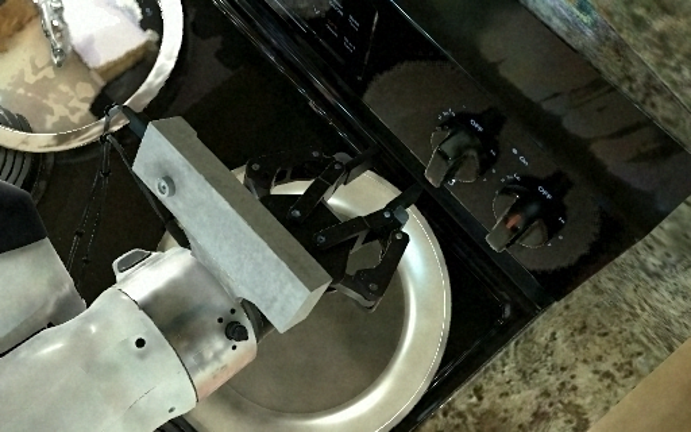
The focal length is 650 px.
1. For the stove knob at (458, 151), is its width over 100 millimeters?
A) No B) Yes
A
